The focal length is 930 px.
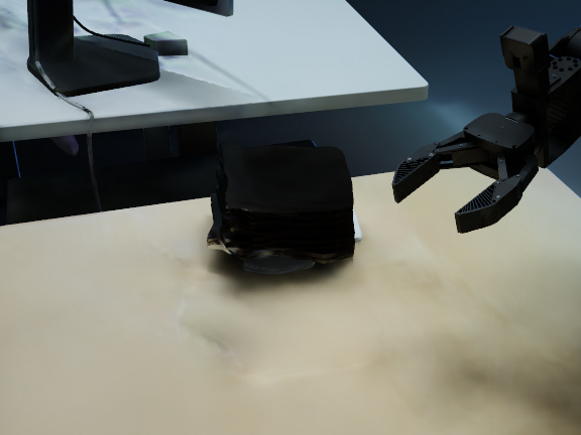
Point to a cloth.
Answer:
(262, 265)

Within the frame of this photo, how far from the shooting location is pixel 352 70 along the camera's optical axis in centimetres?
172.4

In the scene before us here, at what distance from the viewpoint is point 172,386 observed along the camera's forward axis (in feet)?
3.452

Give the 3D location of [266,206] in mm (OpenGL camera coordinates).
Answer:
(-30, 14, -1197)

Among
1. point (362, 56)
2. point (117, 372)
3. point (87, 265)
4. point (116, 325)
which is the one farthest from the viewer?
point (362, 56)

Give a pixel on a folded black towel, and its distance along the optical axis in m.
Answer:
(248,174), 1.264 m

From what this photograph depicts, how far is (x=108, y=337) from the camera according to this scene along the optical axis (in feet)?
3.717

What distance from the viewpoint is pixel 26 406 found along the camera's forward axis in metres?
1.028

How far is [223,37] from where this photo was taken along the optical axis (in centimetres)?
190.1

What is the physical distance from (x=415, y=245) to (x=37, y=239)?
1.768 feet

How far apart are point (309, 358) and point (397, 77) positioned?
0.757 meters

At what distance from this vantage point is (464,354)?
1089 millimetres

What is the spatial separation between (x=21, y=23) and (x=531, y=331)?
136.1cm

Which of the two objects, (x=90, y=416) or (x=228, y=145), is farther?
(x=228, y=145)

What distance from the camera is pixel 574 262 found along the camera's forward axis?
49.43 inches

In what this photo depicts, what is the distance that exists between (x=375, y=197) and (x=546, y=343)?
40.6 centimetres

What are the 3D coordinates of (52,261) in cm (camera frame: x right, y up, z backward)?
(-32.8, -6.1, -128.7)

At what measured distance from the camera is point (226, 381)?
1058mm

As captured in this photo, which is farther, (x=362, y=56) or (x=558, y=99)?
(x=362, y=56)
